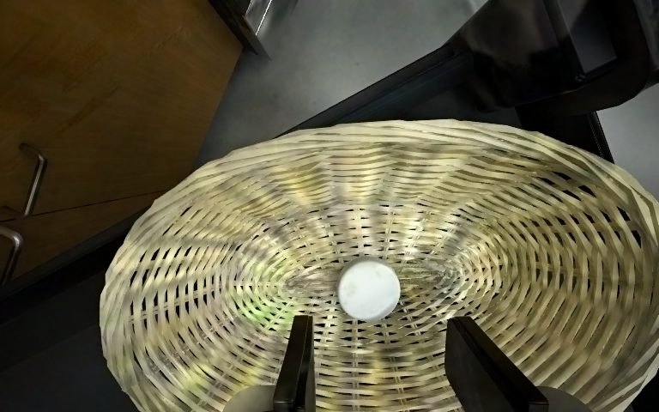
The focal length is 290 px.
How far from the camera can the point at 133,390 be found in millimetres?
131

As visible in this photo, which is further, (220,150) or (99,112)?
(220,150)

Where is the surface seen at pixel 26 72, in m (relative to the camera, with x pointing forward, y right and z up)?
(0.347, -0.361, 0.159)

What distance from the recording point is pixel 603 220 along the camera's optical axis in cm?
12.0

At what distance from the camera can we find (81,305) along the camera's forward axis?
176mm

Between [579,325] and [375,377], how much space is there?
0.10 meters

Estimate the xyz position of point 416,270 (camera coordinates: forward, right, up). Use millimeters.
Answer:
(165, 49, -37)

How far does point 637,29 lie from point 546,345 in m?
0.14

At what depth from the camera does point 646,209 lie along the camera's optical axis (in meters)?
0.11

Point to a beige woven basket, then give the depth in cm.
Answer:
[452, 148], 10.8 cm

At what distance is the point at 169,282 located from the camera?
0.14 metres

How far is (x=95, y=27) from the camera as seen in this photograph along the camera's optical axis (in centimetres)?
40.1

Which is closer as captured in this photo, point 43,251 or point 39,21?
point 39,21

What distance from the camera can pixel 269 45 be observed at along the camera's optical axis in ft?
2.62

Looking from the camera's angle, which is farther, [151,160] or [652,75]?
[151,160]

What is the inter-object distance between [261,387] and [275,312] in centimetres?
10.3

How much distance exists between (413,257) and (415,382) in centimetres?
6.7

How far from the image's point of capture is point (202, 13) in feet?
1.96
